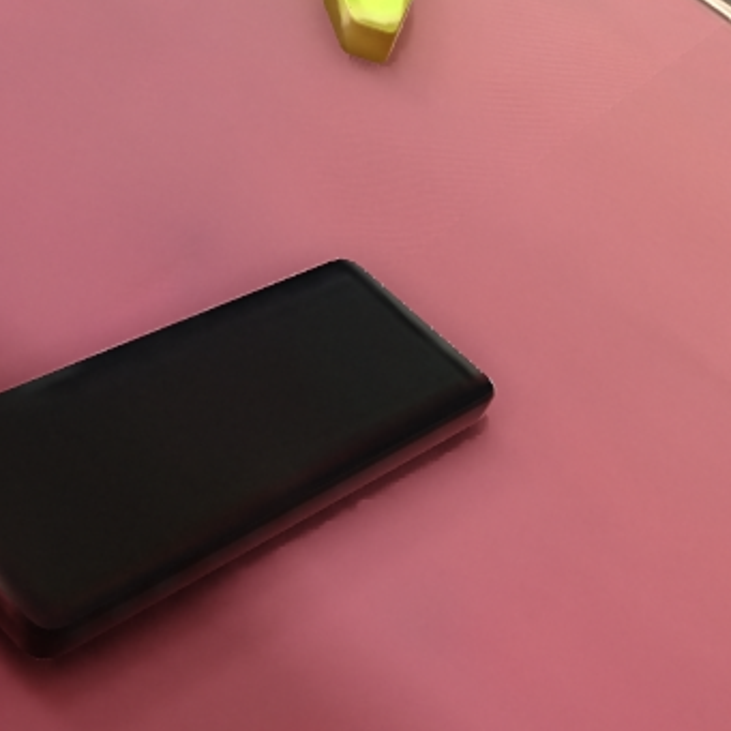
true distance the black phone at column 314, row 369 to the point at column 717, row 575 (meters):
0.132
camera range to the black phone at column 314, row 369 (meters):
0.426
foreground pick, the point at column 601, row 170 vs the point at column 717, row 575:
point at column 717, row 575
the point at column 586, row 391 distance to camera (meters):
0.472
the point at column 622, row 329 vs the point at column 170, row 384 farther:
point at column 622, row 329
